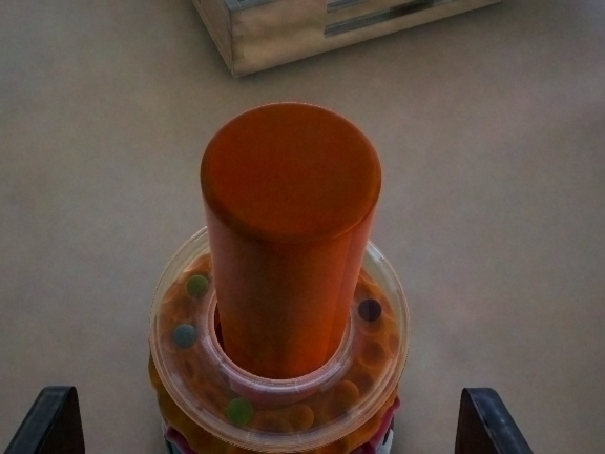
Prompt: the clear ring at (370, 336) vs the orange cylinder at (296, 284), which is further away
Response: the clear ring

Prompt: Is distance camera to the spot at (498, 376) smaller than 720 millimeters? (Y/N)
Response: Y

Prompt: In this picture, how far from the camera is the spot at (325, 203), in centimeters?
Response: 12.8 centimeters

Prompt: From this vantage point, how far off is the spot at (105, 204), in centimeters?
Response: 35.7 centimeters

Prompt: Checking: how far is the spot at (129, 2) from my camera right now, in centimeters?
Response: 45.4 centimeters

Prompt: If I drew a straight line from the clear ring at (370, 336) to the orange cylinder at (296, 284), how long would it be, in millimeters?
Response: 58 millimeters

